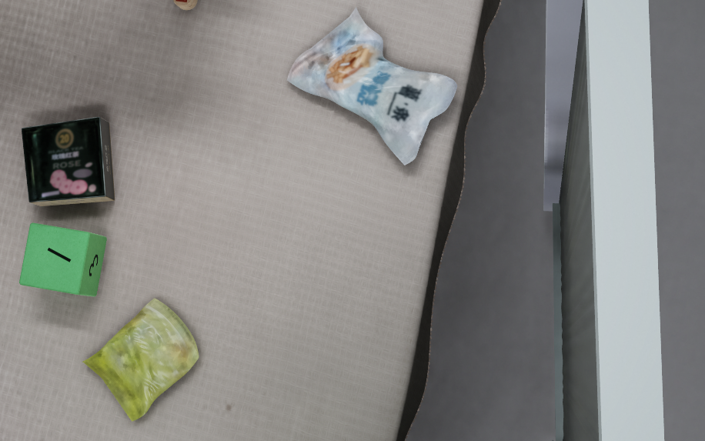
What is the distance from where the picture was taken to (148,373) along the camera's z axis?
166.7 cm

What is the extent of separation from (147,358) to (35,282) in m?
0.147

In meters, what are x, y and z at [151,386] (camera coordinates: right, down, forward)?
(-0.222, 0.183, 1.669)

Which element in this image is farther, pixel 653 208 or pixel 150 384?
pixel 150 384

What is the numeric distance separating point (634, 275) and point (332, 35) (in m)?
1.116

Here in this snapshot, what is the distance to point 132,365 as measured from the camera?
1669 millimetres

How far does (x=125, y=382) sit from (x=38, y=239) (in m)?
0.184

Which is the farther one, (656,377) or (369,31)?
(369,31)

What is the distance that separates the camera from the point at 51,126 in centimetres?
168.8

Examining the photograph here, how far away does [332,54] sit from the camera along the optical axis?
1676mm

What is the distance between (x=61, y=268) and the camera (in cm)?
163.9

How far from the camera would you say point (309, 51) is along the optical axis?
5.519 feet

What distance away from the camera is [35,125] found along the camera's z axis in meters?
1.691

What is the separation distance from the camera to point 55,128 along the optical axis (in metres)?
1.687

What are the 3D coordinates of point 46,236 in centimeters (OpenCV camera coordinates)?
(-33.2, 1.8, 164.4)

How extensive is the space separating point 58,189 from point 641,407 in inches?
46.47
